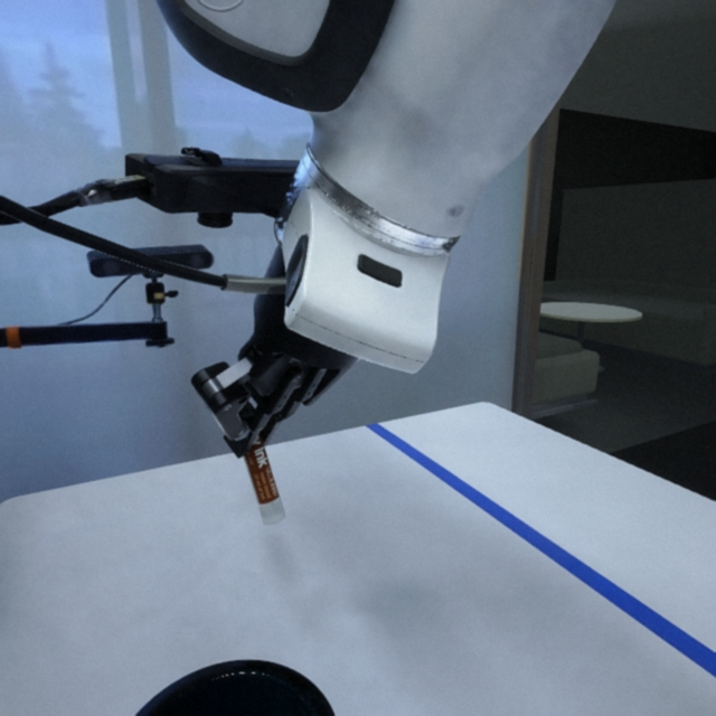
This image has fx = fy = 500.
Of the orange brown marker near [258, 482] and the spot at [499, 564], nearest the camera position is the orange brown marker near [258, 482].
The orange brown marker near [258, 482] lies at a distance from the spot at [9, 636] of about 24.6 cm.
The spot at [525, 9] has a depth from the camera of 16.7 cm.
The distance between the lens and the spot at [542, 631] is 41.2 cm.
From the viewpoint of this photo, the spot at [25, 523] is 56.0 cm away.
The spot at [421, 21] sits 17.6 cm from the camera.
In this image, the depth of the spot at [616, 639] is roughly 40.4 cm.
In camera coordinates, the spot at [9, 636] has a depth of 40.6 cm.
